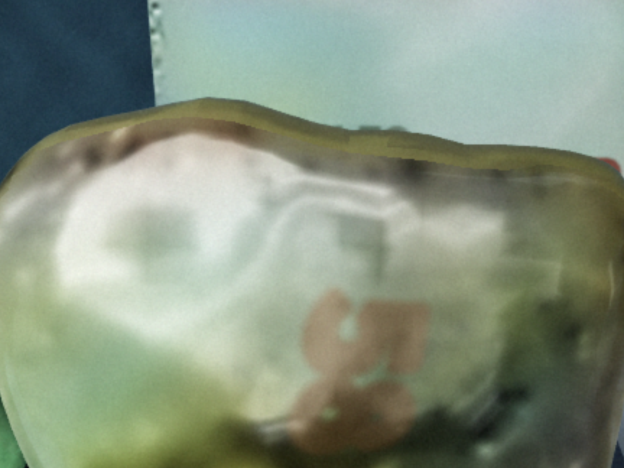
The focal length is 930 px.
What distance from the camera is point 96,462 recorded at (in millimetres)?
79

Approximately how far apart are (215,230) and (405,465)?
0.081 feet

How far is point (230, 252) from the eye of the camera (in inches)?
2.97

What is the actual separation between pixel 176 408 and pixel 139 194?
0.018 meters

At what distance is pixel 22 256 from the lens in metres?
0.078

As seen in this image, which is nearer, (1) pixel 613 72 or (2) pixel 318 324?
(2) pixel 318 324

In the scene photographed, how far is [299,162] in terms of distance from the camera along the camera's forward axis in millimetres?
74

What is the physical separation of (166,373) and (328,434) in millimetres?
14

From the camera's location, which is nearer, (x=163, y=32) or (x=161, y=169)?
(x=161, y=169)

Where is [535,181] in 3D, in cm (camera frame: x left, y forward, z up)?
(-1.7, 7.2, 0.4)

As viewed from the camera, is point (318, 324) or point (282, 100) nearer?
point (318, 324)

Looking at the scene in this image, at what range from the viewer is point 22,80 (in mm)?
236

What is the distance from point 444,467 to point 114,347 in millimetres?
29

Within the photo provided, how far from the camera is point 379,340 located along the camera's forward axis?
0.075 metres

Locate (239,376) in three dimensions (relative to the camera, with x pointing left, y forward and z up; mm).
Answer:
(6, 76, -11)

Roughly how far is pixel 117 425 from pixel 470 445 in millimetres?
29

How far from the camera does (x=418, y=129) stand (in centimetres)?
18.2

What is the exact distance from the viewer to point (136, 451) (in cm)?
7.8

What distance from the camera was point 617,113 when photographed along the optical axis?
0.586 ft

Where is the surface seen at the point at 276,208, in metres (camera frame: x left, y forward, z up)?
(0.003, 0.075, 0.002)
